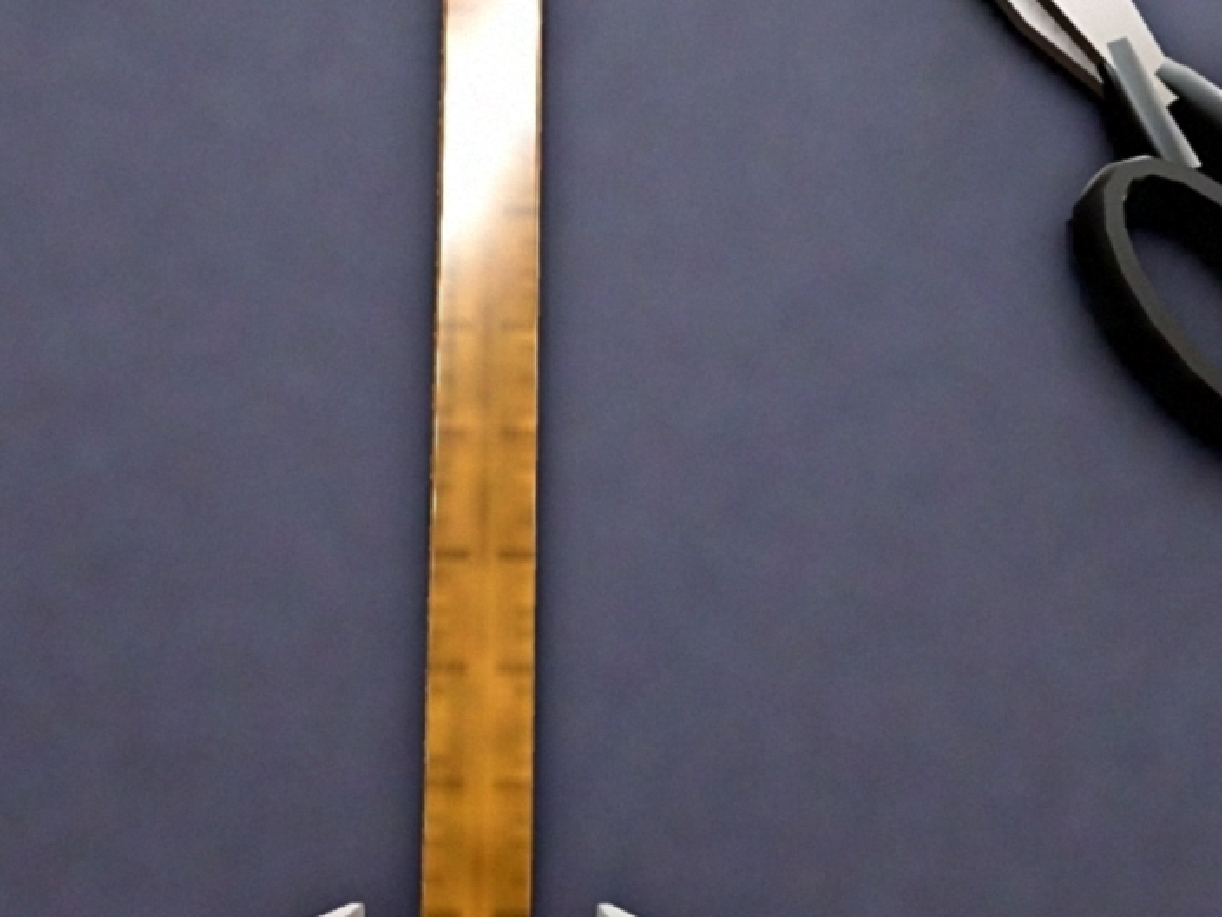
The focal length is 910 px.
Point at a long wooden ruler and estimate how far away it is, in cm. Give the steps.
Location: (481, 855)
Edge pixels: (434, 349), (537, 350)
Apparent span = sqrt((537 - 434)^2 + (350 - 349)^2) = 103 px
Real span ≈ 2.3 cm
Distance from the camera = focal length * real span / apparent span = 910 * 2.3 / 103 = 20.3 cm
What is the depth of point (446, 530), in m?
0.198
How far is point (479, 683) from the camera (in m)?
0.194
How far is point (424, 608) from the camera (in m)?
0.201
